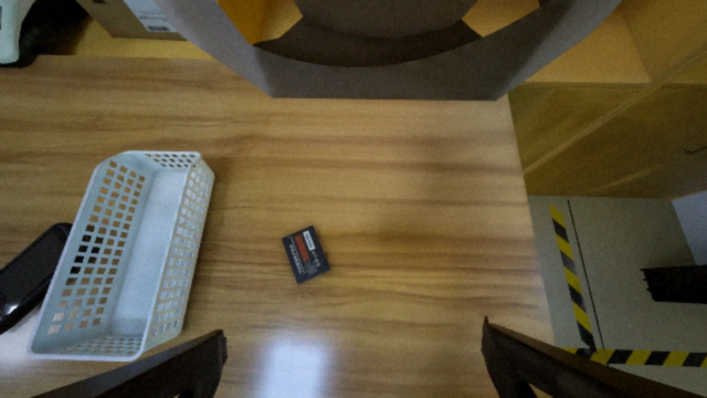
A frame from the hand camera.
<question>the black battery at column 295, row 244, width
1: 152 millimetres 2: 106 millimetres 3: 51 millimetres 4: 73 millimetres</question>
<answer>3: 51 millimetres</answer>
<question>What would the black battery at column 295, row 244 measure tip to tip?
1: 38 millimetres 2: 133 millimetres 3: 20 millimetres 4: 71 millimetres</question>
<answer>4: 71 millimetres</answer>
